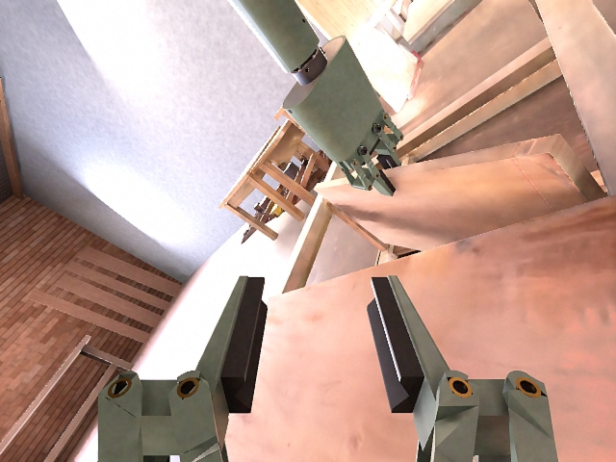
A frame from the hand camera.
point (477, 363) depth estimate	20.0 centimeters
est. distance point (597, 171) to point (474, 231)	32.7 centimeters
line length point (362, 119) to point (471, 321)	24.2 centimeters
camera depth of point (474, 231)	40.4 centimeters
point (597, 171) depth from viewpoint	51.6 centimeters
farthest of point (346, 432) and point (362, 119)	Point (362, 119)
